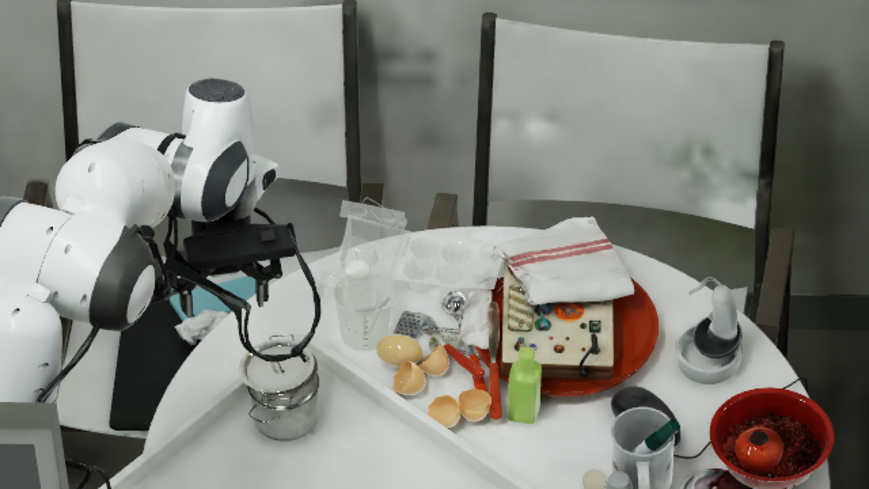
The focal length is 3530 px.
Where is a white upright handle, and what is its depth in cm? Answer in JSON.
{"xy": [723, 318], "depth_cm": 473.0}
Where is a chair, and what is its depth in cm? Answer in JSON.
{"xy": [651, 135], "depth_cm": 528.4}
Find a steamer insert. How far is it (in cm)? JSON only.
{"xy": [302, 394], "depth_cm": 465.1}
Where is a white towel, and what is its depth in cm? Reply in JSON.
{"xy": [577, 257], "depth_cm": 483.9}
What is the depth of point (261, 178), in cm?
437.6
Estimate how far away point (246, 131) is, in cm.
428.6
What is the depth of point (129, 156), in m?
3.938
